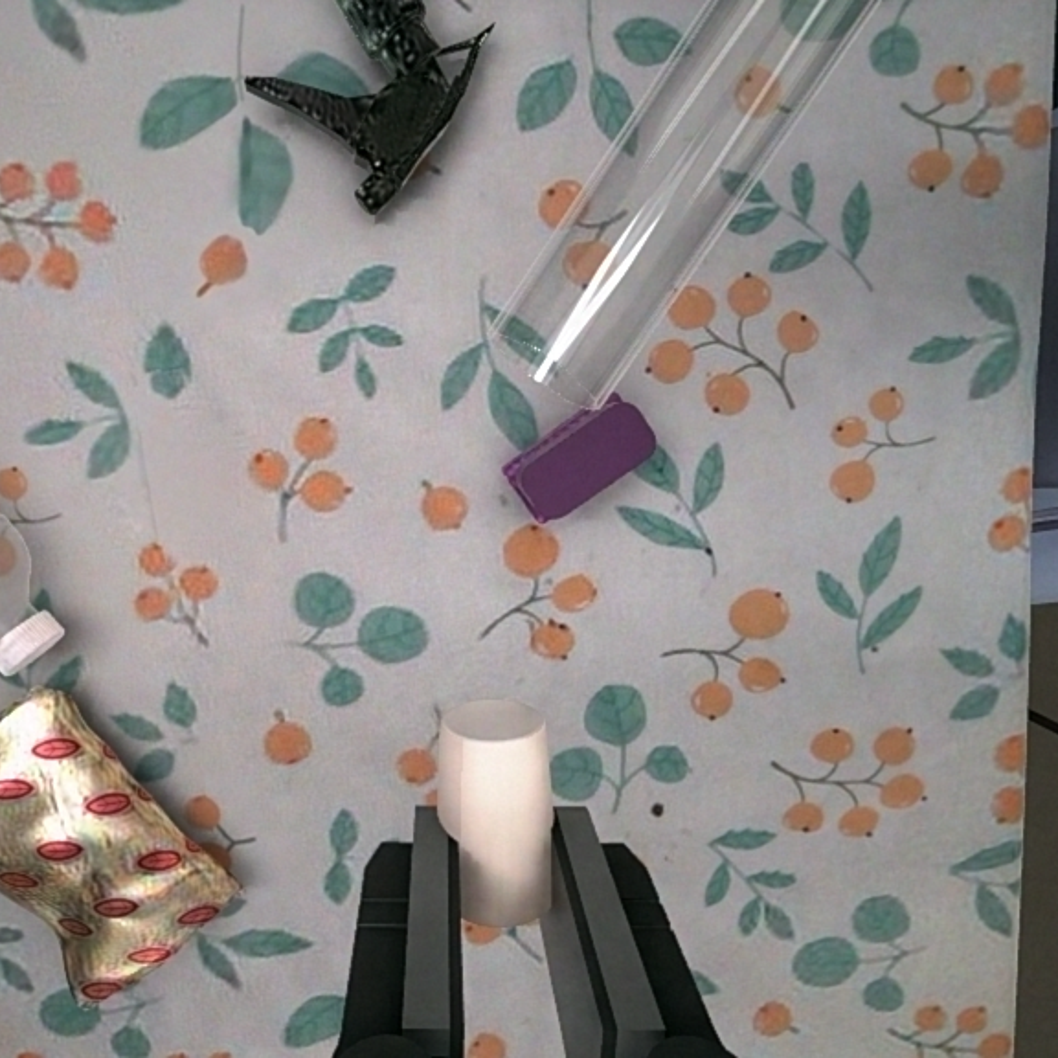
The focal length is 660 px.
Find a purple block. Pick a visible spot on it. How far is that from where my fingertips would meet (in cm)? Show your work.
Where the fingertips would meet: at (501, 886), depth ≈ 10.1 cm
Purple block: at (585, 447), depth ≈ 28.5 cm
Forward = object depth - fingertip depth = 28.5 - 10.1 = 18.4 cm
Right of the fingertips ≈ 5.5 cm
Down from the fingertips ≈ -9.0 cm
Total distance = sqrt(forward^2 + right^2 + down^2) = sqrt(18.4^2 + 5.5^2 + (-9.0)^2) = 21.2 cm
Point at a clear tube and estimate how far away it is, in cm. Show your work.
Pixel: (689, 199)
Edge pixels: (620, 131), (736, 211)
Apparent size = sqrt((736 - 620)^2 + (211 - 131)^2) = 141 px
True size ≈ 1.9 cm
Distance = focal length * true size / apparent size = 660 * 1.9 / 141 = 8.9 cm
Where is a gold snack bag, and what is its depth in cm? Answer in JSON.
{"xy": [144, 882], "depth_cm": 32.5}
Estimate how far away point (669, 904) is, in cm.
36.2
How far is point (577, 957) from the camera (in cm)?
8.0
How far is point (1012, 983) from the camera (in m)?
0.371
